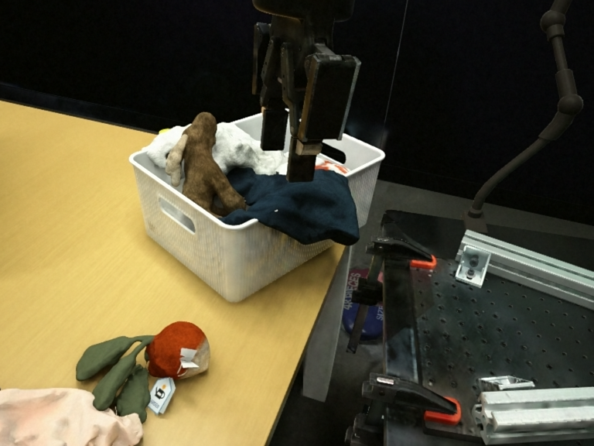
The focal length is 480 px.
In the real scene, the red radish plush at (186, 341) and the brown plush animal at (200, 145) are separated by 34 centimeters, point to point.
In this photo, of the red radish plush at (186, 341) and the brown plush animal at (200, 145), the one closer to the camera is the red radish plush.
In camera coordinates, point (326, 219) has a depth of 74 centimeters.
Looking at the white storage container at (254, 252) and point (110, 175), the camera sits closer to the white storage container at (254, 252).
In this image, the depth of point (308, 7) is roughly 32 centimeters.
